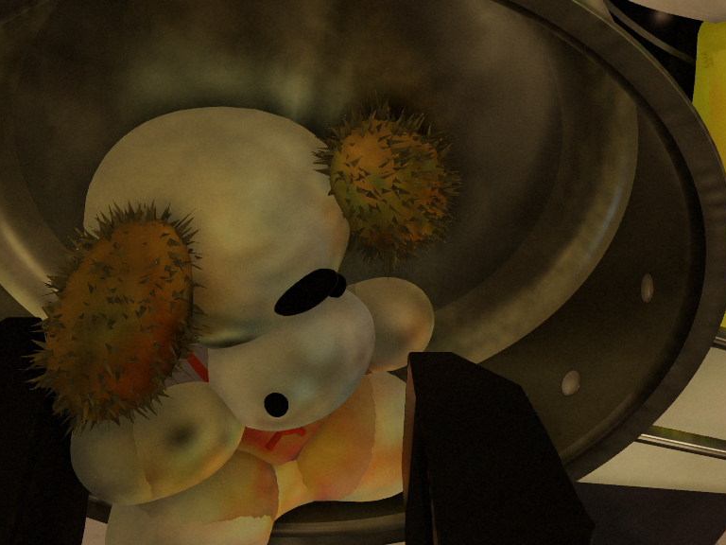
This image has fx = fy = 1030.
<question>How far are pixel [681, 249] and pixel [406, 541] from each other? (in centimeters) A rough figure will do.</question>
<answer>5 centimeters</answer>
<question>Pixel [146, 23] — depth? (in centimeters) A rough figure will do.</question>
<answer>12 centimeters</answer>
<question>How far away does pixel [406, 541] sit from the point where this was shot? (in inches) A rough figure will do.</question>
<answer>5 inches</answer>
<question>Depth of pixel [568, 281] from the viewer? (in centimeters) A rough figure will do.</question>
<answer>15 centimeters</answer>
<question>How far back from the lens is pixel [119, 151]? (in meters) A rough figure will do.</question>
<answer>0.12 meters</answer>
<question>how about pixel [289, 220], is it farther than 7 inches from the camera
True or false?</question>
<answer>false</answer>
